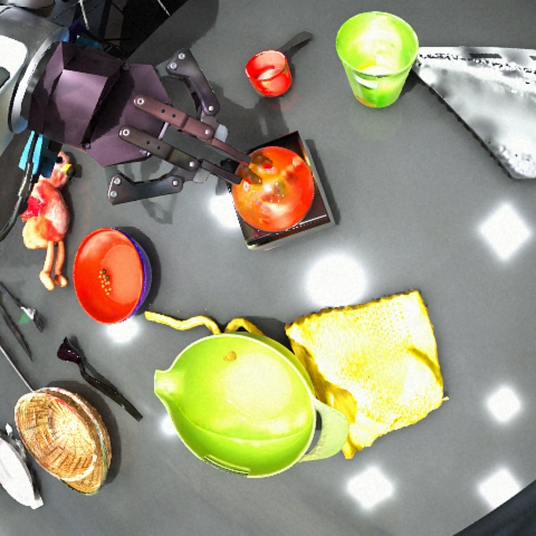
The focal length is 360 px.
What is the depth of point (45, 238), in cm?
49.0
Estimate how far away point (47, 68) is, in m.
0.167
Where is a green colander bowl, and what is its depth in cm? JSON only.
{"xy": [256, 420], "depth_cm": 46.8}
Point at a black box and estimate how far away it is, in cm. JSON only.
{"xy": [262, 195], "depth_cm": 33.7}
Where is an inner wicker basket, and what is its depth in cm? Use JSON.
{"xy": [83, 446], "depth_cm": 54.1}
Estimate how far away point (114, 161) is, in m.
0.231
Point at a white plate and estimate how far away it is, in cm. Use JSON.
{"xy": [6, 462], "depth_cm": 63.0}
